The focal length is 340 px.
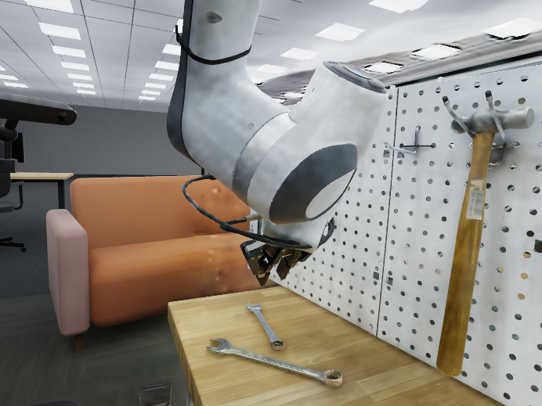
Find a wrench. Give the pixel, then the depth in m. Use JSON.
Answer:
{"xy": [272, 337], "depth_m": 0.544}

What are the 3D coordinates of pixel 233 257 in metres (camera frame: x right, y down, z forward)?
(-0.240, 0.346, 2.148)

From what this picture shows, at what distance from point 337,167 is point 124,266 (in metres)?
1.75

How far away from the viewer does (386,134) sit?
536 mm

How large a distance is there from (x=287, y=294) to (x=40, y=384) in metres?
1.44

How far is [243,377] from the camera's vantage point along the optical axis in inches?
18.00

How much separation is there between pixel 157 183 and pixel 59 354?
1.10m

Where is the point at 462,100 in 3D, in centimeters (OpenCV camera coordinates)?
(25.2, -13.5, 44.0)

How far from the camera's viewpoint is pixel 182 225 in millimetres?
2389

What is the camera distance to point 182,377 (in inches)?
62.66

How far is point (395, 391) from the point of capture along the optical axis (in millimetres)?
438

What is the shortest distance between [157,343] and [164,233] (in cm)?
72.6

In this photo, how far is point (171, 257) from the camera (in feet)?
6.40

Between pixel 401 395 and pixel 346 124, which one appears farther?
pixel 401 395

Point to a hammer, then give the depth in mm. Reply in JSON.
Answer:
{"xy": [482, 151], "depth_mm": 388}

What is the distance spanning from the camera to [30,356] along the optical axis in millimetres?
1717

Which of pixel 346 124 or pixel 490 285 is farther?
pixel 490 285

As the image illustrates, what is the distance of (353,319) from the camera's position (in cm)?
60.6

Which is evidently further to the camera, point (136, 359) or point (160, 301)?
point (160, 301)
